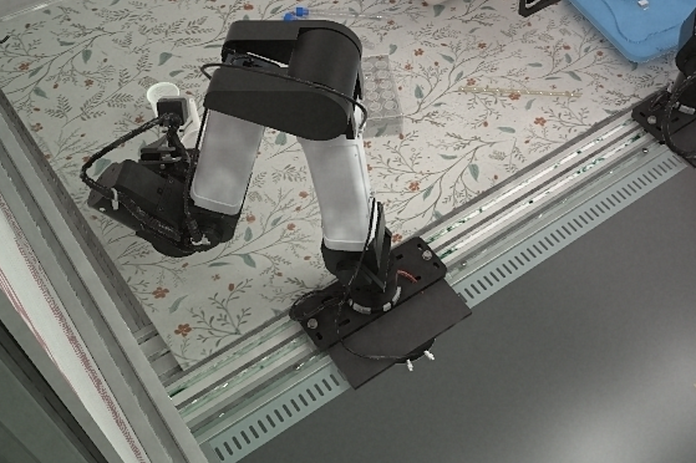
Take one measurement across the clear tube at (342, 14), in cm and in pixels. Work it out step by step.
Physical size ≈ 14.8 cm
Endpoints: (302, 12), (392, 17)
Apparent size = √((392 - 302)² + (17 - 12)²) = 90 px
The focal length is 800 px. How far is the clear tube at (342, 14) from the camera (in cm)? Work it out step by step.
Depth = focal length · physical size / apparent size = 800 · 14.8 / 90 = 131.6 cm
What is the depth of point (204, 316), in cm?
100.2
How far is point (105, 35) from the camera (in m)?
1.28
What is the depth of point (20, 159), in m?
0.65
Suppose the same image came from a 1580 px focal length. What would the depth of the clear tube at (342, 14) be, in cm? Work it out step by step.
Depth = focal length · physical size / apparent size = 1580 · 14.8 / 90 = 259.8 cm
